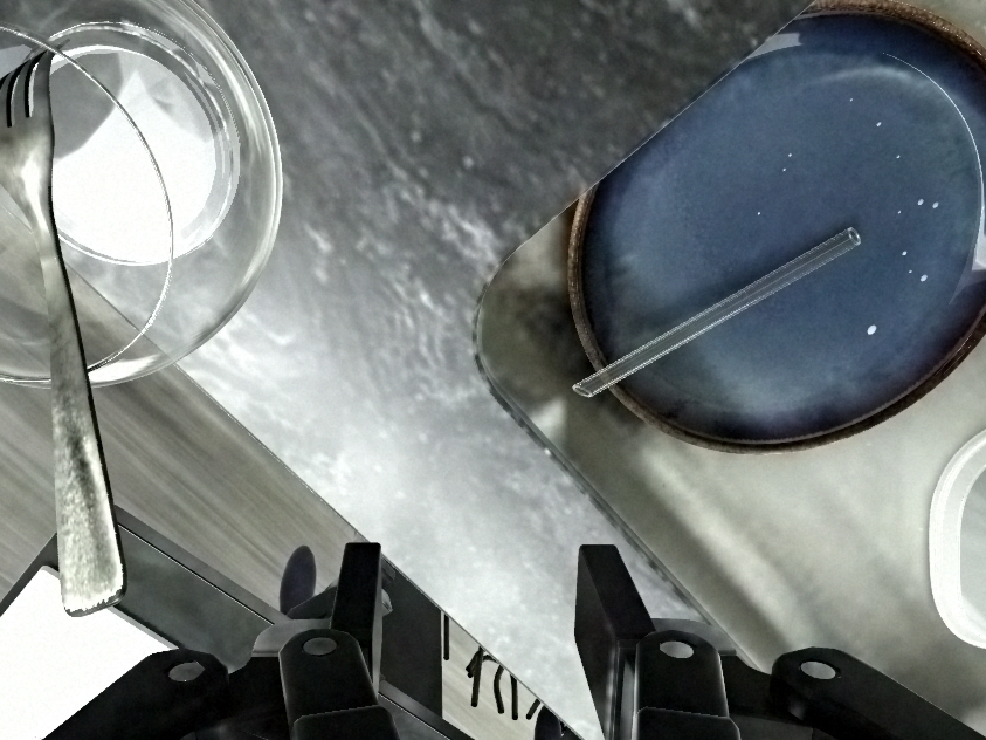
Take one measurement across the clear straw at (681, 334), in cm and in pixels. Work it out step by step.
Actual size ≈ 15.5 cm
Endpoints: (579, 393), (858, 233)
Size in pixels = √((858 − 579)² + (393 − 233)²) = 322 px
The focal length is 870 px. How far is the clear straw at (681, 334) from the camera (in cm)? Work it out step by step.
Distance from the camera = focal length × actual size ÷ size in pixels = 870 × 15.5 ÷ 322 = 41.9 cm
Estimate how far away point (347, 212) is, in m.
0.307
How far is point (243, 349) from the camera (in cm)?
33.2
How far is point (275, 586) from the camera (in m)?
1.454
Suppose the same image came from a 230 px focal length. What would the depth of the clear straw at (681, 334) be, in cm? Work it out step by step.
Distance from the camera = focal length × actual size ÷ size in pixels = 230 × 15.5 ÷ 322 = 11.1 cm
